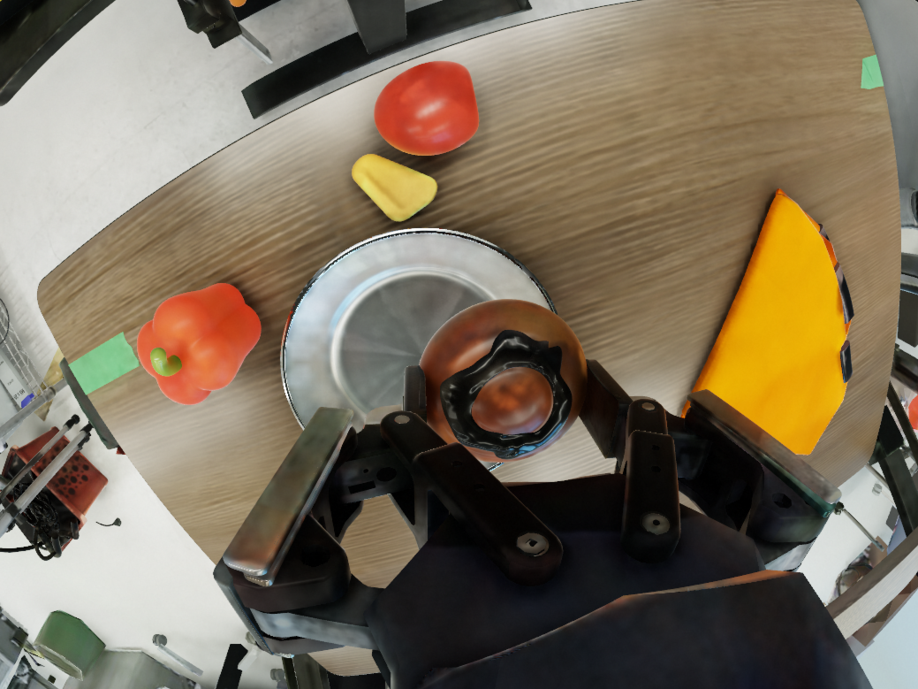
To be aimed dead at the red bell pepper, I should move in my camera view up.
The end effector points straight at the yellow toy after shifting 0.049 m left and 0.078 m up.
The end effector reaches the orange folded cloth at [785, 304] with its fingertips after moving 0.194 m right, 0.026 m up and 0.043 m forward.
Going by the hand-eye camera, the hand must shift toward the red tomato up.
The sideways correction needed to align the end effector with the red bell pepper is 0.117 m left.
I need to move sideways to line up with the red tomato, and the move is 0.036 m left.
